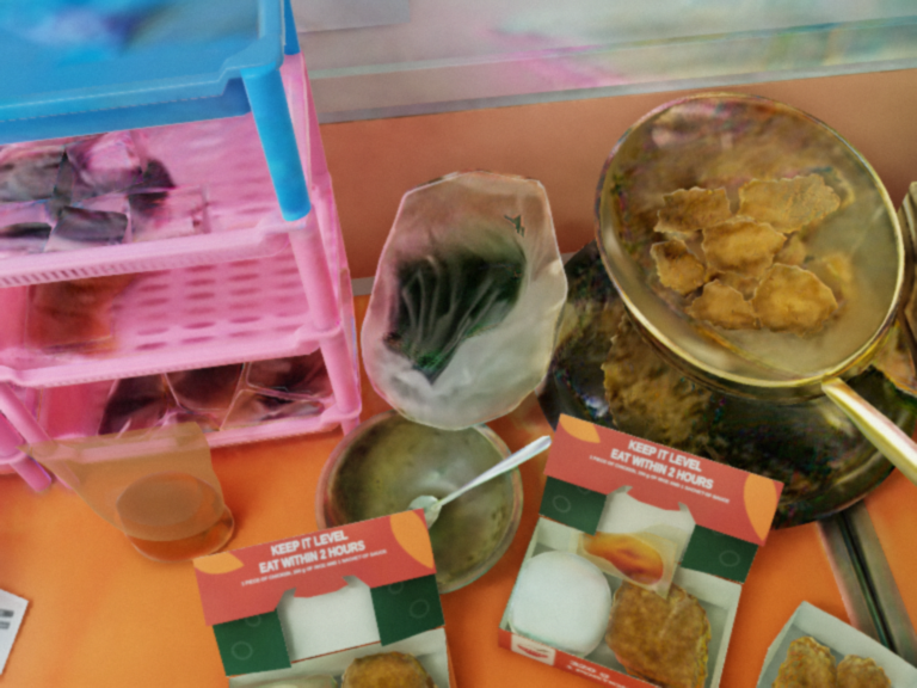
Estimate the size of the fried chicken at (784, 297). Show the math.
True size ≈ 7.1 cm
Opposite edges: (760, 280), (823, 325)
Apparent size = √((823 − 760)² + (325 − 280)²) = 77 px
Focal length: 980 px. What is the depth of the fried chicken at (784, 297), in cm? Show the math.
Depth = focal length × true size ÷ apparent size = 980 × 7.1 ÷ 77 = 90.4 cm
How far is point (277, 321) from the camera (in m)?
0.848
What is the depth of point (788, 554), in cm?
87.3
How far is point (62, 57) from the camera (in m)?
0.650
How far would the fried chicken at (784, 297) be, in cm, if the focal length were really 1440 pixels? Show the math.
Depth = focal length × true size ÷ apparent size = 1440 × 7.1 ÷ 77 = 132.8 cm
